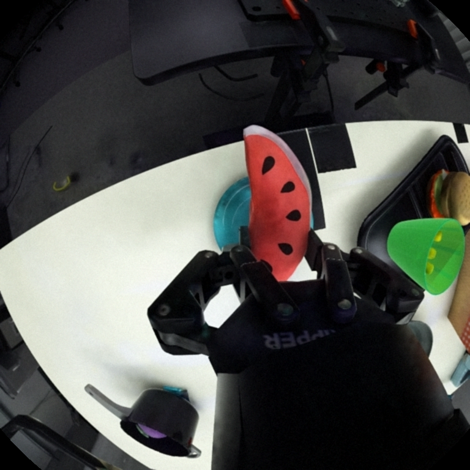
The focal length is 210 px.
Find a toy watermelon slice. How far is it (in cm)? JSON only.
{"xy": [288, 219], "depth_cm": 14.5}
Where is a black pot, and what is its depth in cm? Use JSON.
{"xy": [157, 409], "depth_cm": 20.9}
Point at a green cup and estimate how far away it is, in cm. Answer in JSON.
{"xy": [410, 240], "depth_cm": 15.7}
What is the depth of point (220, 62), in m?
0.17
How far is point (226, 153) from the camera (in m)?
0.20
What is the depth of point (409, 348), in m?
0.03
